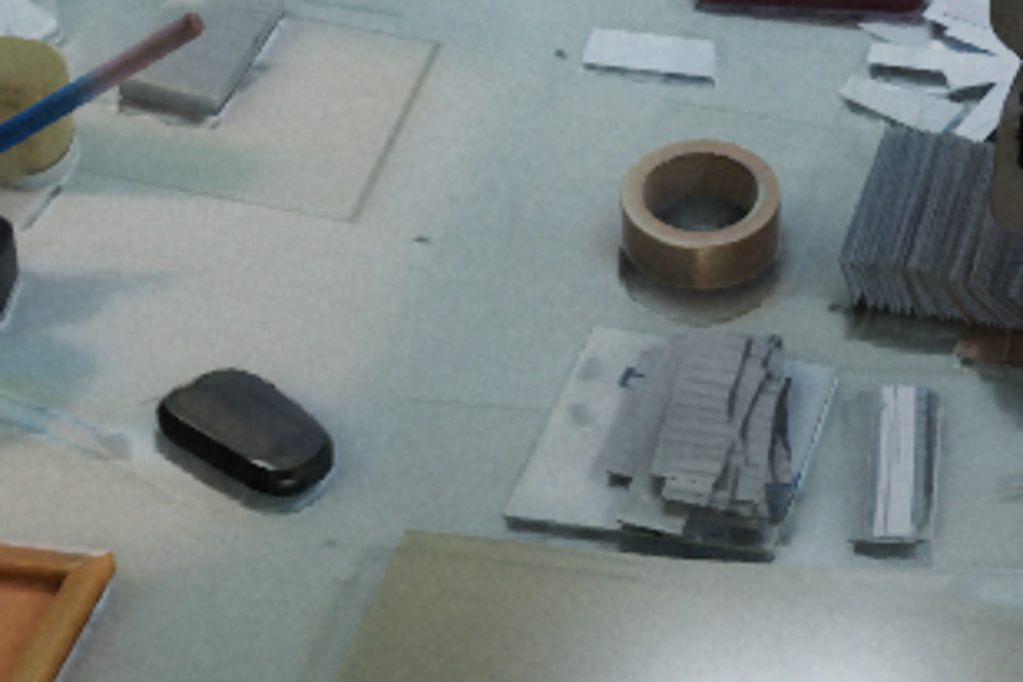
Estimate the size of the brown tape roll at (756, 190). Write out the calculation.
True size ≈ 9.9 cm
Edges: (623, 213), (781, 213)
Size in pixels = 781 - 623 = 158 px
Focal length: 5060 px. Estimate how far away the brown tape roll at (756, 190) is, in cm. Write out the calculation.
Depth = focal length * true size / size in pixels = 5060 * 9.9 / 158 = 317.1 cm
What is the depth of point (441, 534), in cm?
300.4
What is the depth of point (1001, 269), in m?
3.14
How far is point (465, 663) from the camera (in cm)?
292.2
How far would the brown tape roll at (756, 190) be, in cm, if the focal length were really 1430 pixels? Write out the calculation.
Depth = focal length * true size / size in pixels = 1430 * 9.9 / 158 = 89.6 cm
